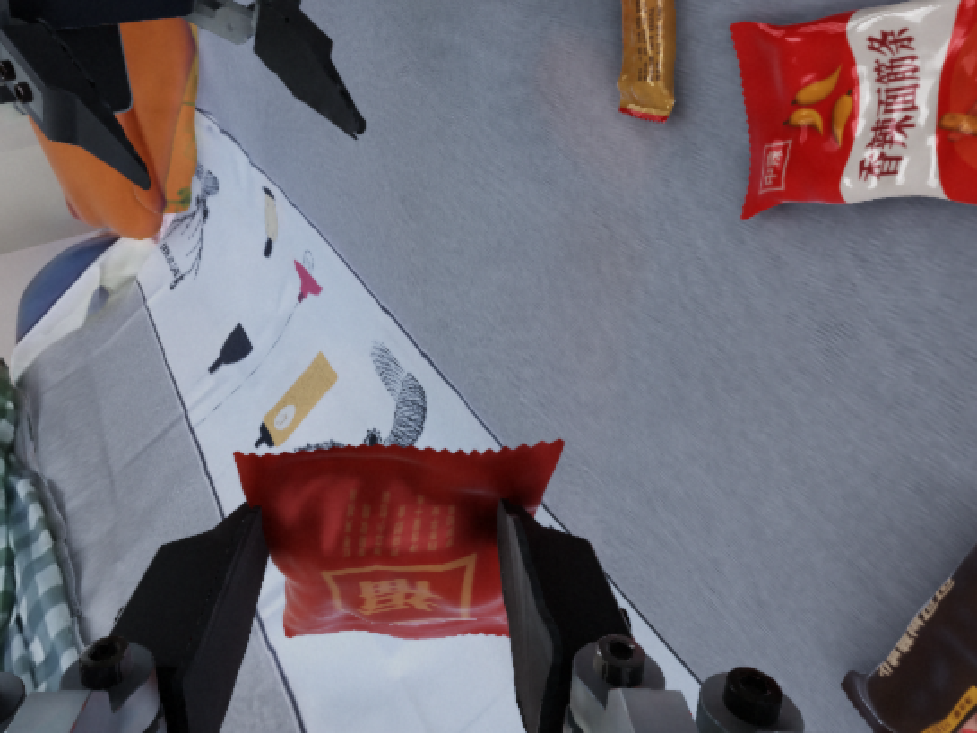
alignment offset from the gripper axis to the red spicy snack packet located at 834,104 ... Right by 13.0 centimetres, up by 8.1 centimetres
